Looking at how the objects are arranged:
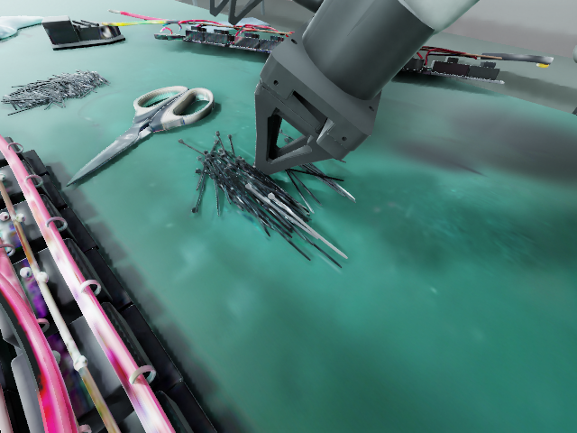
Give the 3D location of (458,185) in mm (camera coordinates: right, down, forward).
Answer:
(143, -26, 241)

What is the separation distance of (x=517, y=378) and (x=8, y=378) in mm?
235

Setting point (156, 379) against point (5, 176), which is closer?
point (156, 379)

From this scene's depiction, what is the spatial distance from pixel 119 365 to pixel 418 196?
220mm

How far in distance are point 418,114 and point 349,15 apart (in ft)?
0.76

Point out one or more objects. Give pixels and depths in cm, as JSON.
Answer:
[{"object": "black wiring assembly", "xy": [96, 34], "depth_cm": 50.8}, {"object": "cable tie", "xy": [314, 232], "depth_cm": 19.8}, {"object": "scissors", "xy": [180, 97], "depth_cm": 32.6}]

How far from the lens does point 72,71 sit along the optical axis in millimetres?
418

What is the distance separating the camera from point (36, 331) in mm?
108

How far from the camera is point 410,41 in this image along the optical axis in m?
0.14

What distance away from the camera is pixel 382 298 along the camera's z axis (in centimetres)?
16.7

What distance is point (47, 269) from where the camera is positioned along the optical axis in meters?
0.14

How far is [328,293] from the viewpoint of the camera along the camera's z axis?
0.554ft

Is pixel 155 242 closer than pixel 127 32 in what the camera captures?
Yes

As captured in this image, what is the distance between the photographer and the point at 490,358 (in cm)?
14.4

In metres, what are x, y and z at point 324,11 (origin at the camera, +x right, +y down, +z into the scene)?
(0.018, -0.105, 0.147)

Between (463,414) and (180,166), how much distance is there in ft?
0.83

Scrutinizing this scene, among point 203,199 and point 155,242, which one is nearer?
point 155,242

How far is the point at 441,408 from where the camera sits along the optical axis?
0.423ft
